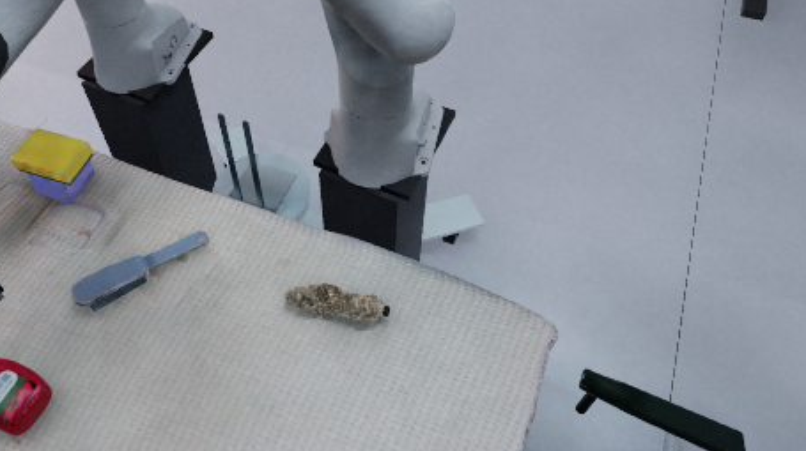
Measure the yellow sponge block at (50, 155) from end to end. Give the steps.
Real size ≈ 10.6 cm
Edges: (19, 146), (84, 165)
Size in pixels = √((84 - 19)² + (165 - 146)²) = 68 px
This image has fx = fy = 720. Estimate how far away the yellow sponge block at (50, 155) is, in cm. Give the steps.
Depth = focal length · real size / size in pixels = 720 · 10.6 / 68 = 112.2 cm
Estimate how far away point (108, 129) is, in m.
1.41
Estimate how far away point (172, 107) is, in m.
1.38
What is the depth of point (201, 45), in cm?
136.7
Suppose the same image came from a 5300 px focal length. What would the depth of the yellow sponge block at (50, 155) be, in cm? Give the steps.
Depth = focal length · real size / size in pixels = 5300 · 10.6 / 68 = 826.2 cm
